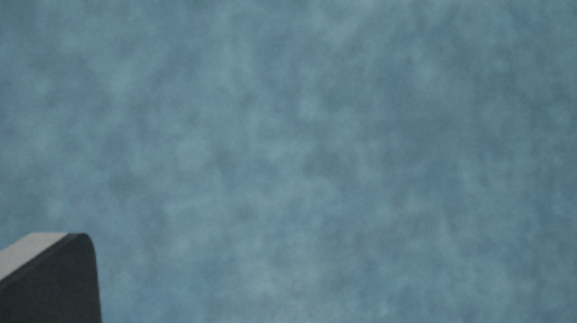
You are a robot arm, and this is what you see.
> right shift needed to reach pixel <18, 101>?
no
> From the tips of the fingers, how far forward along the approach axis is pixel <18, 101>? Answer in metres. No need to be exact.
About 0.23 metres, forward only.
